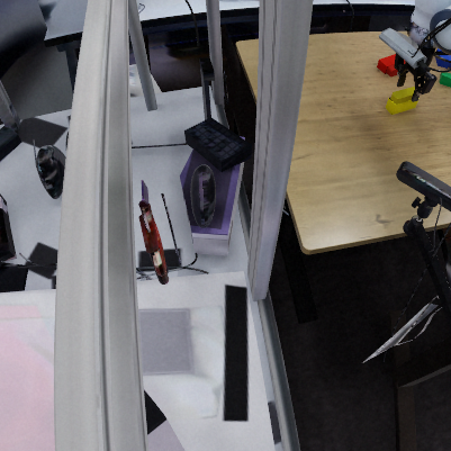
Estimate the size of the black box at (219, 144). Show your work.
Physical size ≈ 14.8 cm
Endpoints: (195, 124), (241, 162)
Size in pixels = √((241 - 195)² + (162 - 124)²) = 60 px
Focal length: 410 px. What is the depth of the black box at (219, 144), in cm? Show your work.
Distance = focal length · physical size / size in pixels = 410 · 14.8 / 60 = 101.1 cm
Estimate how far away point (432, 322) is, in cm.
141.8
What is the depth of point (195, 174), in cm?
86.7
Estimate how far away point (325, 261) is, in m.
1.628
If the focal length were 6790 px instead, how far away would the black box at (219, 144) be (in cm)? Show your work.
Distance = focal length · physical size / size in pixels = 6790 · 14.8 / 60 = 1674.9 cm
